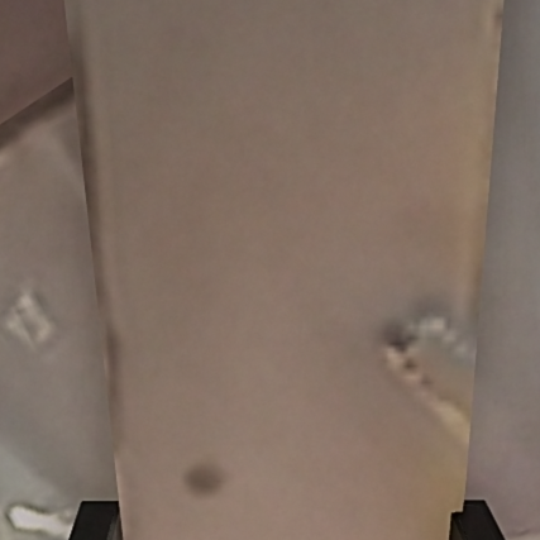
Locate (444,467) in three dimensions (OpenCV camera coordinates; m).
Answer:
(0.032, 0.037, 0.167)

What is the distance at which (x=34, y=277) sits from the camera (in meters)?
0.17

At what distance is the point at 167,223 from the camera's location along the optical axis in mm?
154

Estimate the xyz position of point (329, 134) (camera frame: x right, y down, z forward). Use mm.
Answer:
(9, -21, 152)

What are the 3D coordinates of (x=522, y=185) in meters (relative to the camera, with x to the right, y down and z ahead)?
(0.045, -0.014, 0.169)

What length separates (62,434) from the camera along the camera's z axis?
0.578 ft

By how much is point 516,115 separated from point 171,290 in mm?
67

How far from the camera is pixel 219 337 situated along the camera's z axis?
15.9cm

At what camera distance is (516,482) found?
7.21 inches

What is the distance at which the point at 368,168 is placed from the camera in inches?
6.03

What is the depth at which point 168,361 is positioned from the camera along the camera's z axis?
0.16 metres

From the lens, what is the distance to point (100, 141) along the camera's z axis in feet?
0.49

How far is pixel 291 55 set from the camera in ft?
0.49

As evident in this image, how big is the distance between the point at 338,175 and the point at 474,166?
0.02 metres
